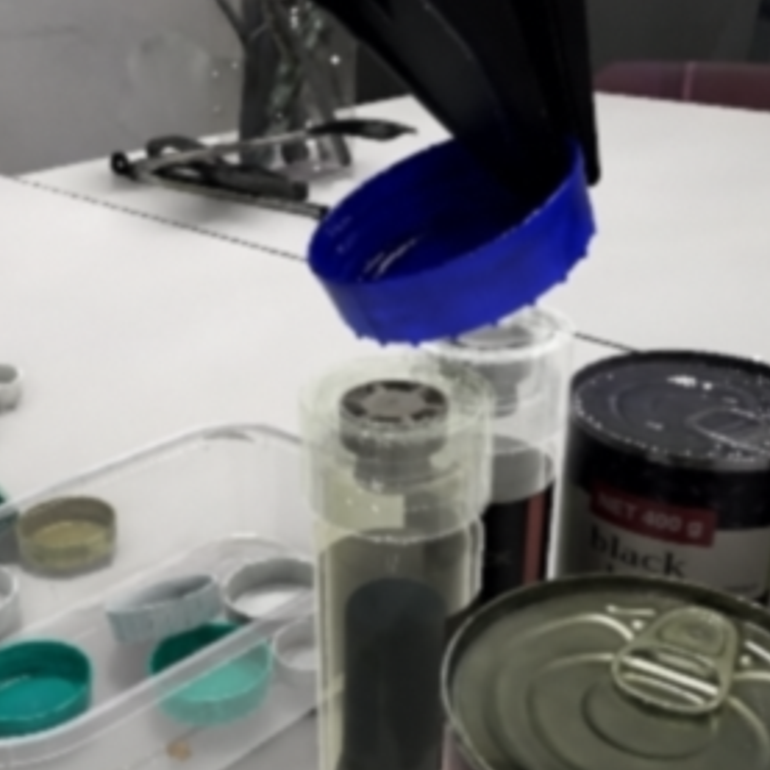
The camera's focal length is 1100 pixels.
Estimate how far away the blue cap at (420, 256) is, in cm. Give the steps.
Real size ≈ 3.8 cm
Edge pixels: (331, 301), (583, 175)
Apparent size = √((583 - 331)² + (301 - 175)²) = 282 px
Depth = focal length · real size / apparent size = 1100 · 3.8 / 282 = 14.8 cm
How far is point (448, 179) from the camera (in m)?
0.176
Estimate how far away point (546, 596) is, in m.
0.226
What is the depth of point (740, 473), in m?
0.282
